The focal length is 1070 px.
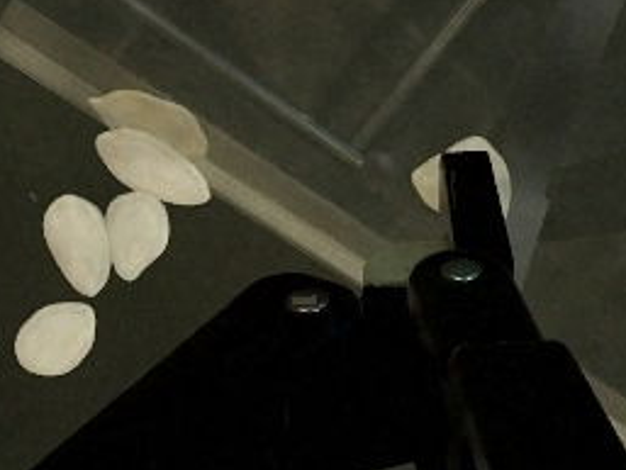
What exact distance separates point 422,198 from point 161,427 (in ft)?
0.325

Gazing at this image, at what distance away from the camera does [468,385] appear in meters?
0.097

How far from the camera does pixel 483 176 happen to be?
155 mm

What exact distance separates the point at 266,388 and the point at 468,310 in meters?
0.023

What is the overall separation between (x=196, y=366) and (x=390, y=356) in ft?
0.076

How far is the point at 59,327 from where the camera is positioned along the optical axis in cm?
20.4

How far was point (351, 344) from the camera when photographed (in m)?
0.120

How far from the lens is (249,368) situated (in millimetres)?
109

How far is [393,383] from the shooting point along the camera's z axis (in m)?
0.122

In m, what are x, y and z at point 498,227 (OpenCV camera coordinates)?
(0.025, -0.001, 0.141)

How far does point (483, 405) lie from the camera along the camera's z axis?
9.4cm

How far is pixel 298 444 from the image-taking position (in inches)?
4.90

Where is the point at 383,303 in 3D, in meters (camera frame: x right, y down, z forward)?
(0.009, 0.008, 0.131)

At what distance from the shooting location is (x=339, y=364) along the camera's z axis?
0.119 metres

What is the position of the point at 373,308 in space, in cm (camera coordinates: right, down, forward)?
(0.7, 0.9, 13.0)
